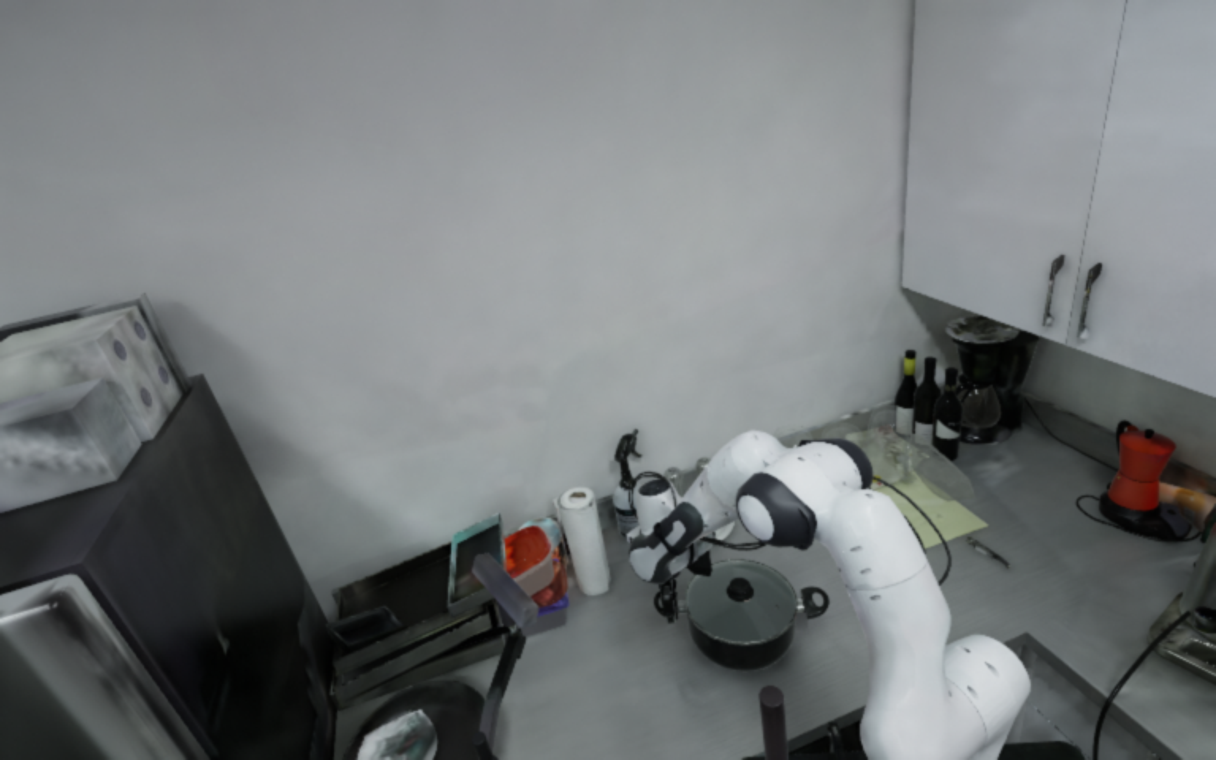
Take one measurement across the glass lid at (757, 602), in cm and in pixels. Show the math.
Physical size ~ 24.2 cm
Endpoints: (685, 602), (797, 602)
Size in pixels = 797 - 685 = 112 px
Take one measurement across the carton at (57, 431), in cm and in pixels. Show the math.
Physical size ~ 17.1 cm
Endpoints: (46, 391), (75, 492)
Size in pixels = sqrt((75 - 46)**2 + (492 - 391)**2) = 105 px
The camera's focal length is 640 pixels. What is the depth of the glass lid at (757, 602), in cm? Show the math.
Depth = focal length * physical size / size in pixels = 640 * 24.2 / 112 = 138.3 cm
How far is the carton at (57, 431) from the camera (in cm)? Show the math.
Depth = focal length * physical size / size in pixels = 640 * 17.1 / 105 = 104.2 cm
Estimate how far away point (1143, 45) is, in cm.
112.7
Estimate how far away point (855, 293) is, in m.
1.860
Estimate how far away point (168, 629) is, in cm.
95.7
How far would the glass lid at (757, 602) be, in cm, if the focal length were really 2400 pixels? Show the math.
Depth = focal length * physical size / size in pixels = 2400 * 24.2 / 112 = 518.6 cm
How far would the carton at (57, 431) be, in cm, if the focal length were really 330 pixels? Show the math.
Depth = focal length * physical size / size in pixels = 330 * 17.1 / 105 = 53.7 cm
